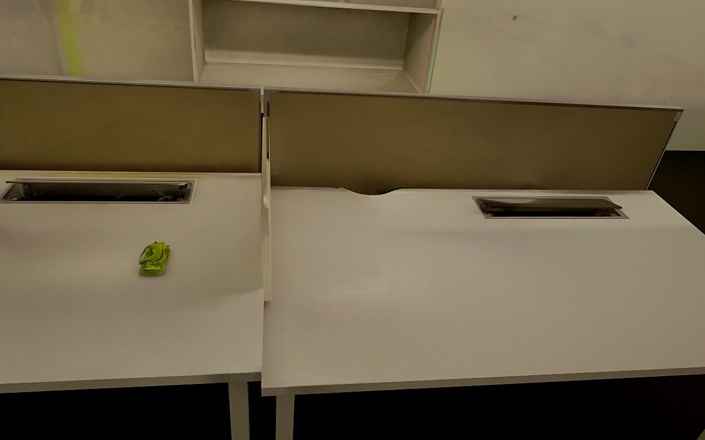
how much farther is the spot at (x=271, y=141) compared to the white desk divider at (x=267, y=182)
Approximately 0.41 meters.
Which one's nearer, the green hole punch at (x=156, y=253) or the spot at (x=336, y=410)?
the green hole punch at (x=156, y=253)
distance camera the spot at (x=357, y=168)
The spot at (x=357, y=168) sits about 1.72 meters away.
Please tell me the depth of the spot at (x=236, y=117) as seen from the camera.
Estimated at 1.57 meters.
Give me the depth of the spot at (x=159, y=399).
Close to 1.78 meters.
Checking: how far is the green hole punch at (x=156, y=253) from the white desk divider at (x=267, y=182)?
Around 0.31 meters.
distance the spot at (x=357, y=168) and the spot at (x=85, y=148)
Roughly 0.83 meters.
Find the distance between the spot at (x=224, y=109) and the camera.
I'd say 1.55 meters.
